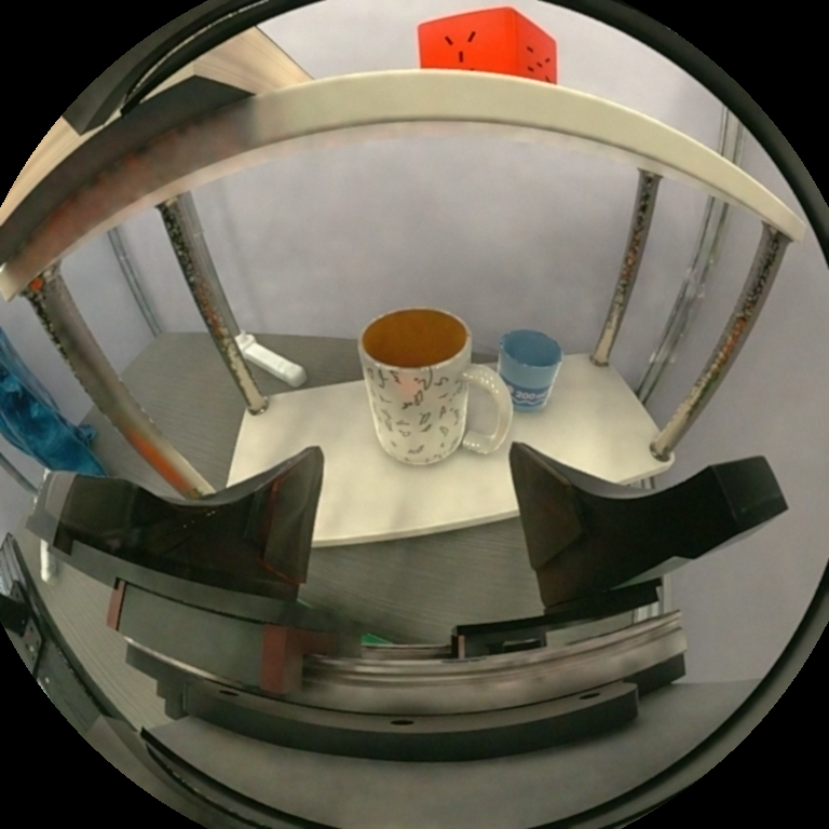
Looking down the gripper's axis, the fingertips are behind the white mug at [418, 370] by 7.7 centimeters.
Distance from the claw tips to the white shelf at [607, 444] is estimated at 26.5 centimeters.
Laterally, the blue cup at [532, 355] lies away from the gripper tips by 13.8 centimeters to the right.
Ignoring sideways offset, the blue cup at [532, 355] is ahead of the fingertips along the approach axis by 19.3 centimeters.
